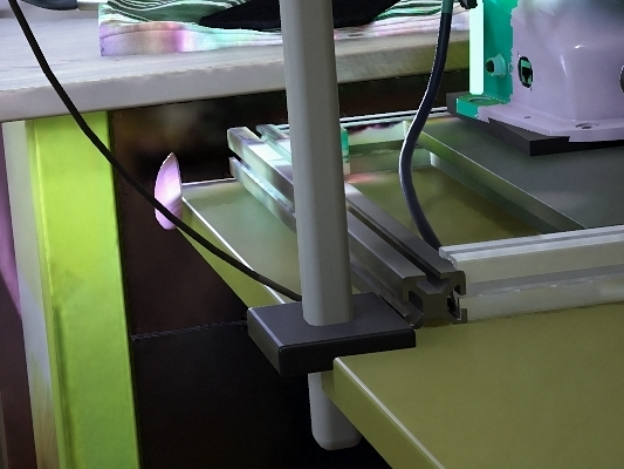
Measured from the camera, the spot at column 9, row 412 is 8 feet away.
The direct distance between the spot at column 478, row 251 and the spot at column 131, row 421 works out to 2 feet.
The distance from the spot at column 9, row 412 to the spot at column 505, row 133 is 3 feet.
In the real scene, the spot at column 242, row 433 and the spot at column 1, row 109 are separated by 1 foot, point to point.
